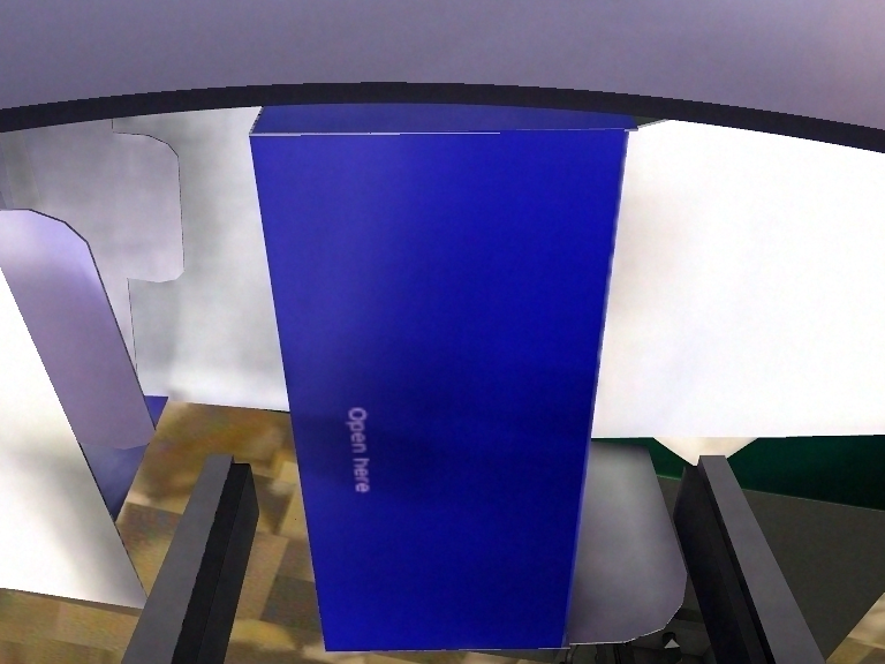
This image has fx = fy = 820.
point (x=623, y=574) vs point (x=552, y=302) closer to fingers	point (x=552, y=302)
point (x=416, y=119) along-axis offset from fingertips	2.1 centimetres
